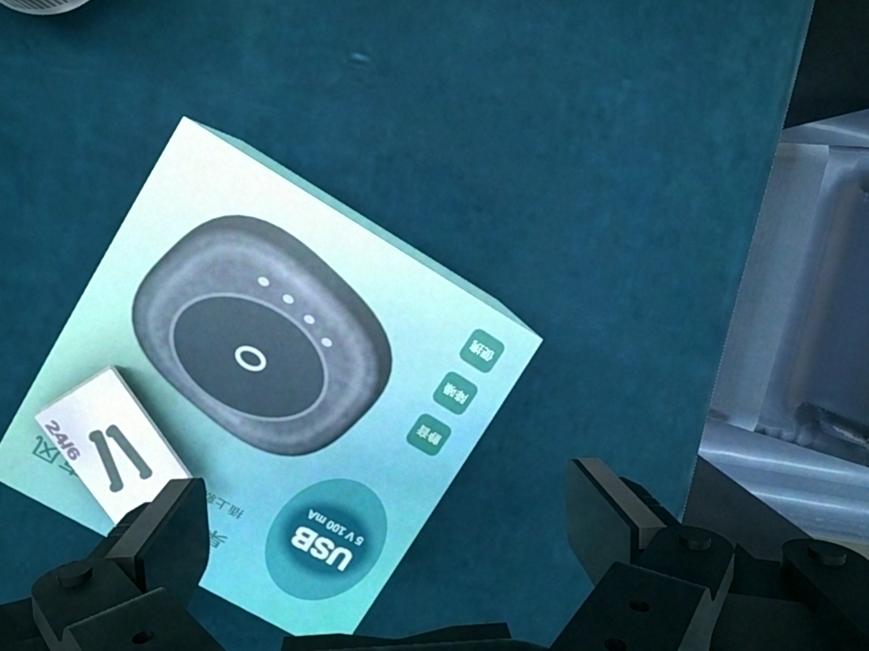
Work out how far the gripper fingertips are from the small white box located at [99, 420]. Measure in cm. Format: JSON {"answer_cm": 13.0}
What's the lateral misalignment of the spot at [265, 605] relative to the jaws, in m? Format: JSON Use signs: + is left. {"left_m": 0.050}
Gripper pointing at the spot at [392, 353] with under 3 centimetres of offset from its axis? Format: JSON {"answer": true}
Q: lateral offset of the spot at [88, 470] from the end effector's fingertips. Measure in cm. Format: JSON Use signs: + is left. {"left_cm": 10.9}
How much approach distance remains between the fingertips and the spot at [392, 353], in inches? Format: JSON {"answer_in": 3.6}
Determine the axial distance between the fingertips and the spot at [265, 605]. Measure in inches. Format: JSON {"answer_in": 3.7}
